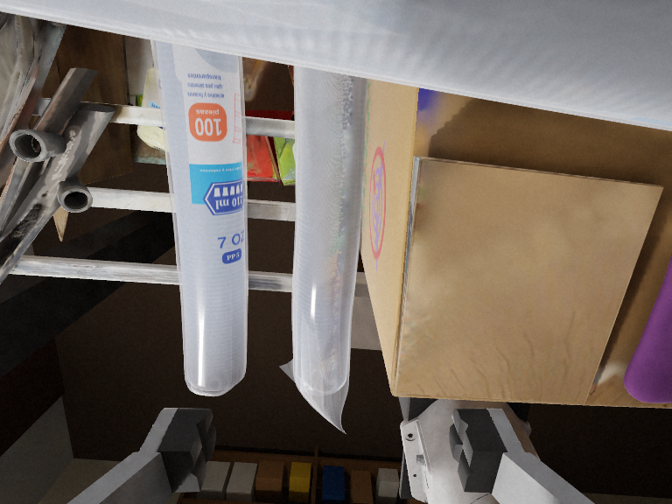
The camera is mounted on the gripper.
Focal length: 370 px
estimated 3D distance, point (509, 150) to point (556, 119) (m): 0.023
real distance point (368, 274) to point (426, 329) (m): 0.140
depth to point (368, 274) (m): 0.319
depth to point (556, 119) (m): 0.160
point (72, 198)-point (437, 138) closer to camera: point (437, 138)
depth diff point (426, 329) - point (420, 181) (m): 0.031
